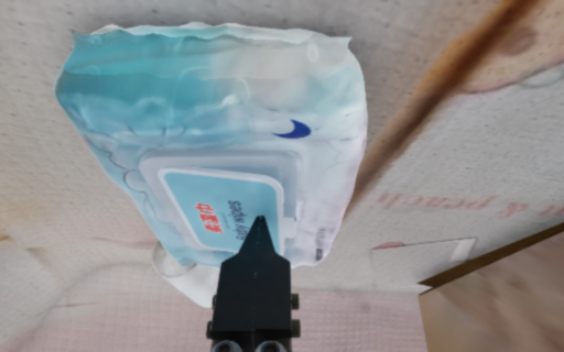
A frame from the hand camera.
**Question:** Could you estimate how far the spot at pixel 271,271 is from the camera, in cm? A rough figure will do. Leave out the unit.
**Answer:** 11

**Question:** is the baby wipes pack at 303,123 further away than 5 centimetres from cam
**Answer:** Yes

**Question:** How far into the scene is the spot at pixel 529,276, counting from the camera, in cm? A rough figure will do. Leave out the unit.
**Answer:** 26

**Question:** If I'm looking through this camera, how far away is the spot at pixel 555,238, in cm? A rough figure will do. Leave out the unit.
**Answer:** 24

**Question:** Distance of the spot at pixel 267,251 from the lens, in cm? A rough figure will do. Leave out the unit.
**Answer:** 12

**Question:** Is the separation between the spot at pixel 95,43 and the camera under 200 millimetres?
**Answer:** Yes

